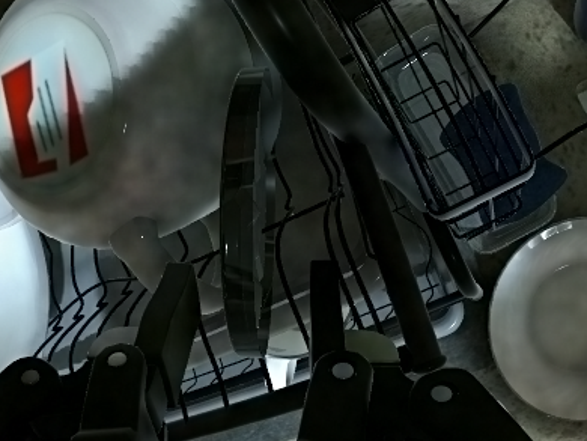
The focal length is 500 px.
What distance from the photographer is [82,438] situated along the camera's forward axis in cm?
7.5

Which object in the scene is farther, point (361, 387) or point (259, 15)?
point (259, 15)

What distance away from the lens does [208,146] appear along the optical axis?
0.520ft

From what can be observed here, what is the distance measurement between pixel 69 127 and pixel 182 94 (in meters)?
0.04

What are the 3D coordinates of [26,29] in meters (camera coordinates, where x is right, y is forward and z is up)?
(-0.092, 0.147, 0.065)

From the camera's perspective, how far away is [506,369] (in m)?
0.40

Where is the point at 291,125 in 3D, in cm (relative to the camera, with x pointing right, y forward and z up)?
(-0.1, 26.0, 5.0)

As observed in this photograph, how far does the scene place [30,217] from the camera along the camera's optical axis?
168 mm

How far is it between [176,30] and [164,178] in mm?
46

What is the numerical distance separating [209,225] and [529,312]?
342 mm

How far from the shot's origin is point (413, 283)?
0.15 m

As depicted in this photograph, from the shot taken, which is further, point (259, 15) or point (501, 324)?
point (501, 324)

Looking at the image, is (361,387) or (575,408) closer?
(361,387)

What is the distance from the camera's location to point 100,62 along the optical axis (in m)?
0.14

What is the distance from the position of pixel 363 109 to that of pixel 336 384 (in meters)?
0.09

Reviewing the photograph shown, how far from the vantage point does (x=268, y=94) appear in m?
0.20

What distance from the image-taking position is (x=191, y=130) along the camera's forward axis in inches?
5.98
